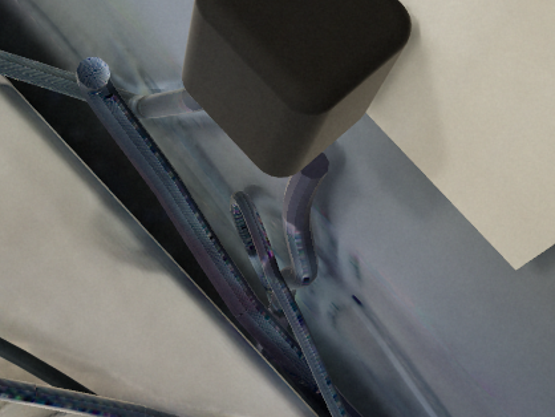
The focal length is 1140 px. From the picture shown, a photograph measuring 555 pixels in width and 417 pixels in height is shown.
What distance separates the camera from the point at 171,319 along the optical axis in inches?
14.40

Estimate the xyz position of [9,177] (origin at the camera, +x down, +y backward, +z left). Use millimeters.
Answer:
(-10, -371, 86)

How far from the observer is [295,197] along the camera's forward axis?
28.8 cm

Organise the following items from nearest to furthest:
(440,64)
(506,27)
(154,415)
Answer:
(506,27) → (440,64) → (154,415)

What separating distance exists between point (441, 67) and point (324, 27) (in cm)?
2.4

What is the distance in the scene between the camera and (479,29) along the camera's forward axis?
0.612 ft

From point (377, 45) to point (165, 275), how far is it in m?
0.189

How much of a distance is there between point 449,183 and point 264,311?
148 millimetres

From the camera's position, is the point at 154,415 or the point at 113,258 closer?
the point at 154,415

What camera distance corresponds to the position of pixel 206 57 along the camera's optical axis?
20.7 centimetres

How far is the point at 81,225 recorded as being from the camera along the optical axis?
370mm

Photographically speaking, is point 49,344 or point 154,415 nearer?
point 154,415

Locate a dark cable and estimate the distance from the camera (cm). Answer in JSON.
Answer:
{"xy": [222, 279], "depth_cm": 36.6}

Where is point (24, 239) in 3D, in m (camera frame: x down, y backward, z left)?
(0.010, -0.366, 0.080)

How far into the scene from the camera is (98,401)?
0.321 meters

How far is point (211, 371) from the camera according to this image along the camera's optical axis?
36.3cm

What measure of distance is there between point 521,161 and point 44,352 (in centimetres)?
19.9

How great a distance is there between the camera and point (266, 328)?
1.210ft
